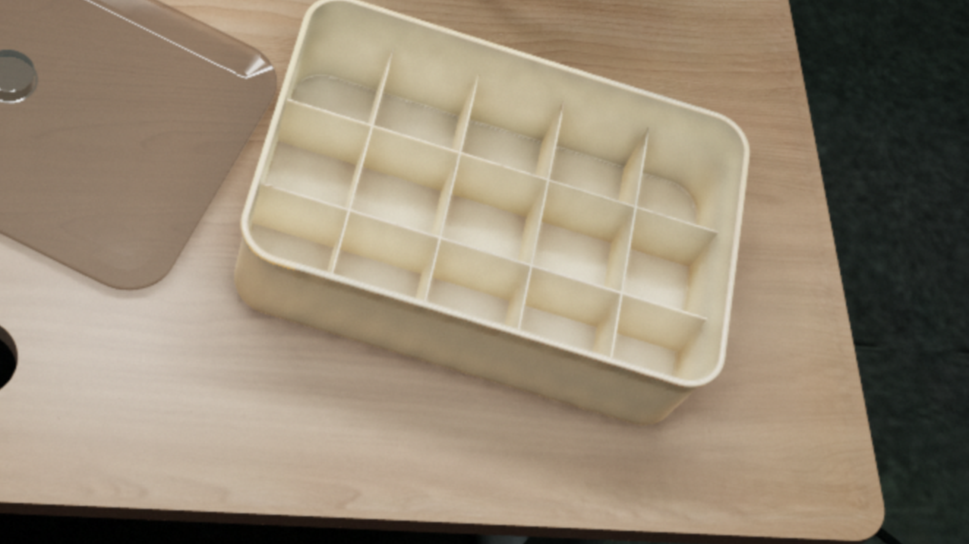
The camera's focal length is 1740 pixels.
Along the camera's viewing axis, the cream divided box at (611, 293) is 104 centimetres out.
The physical width of the cream divided box at (611, 293) comes out to 20 centimetres.
Measured end to end, the cream divided box at (611, 293) is approximately 30 centimetres.
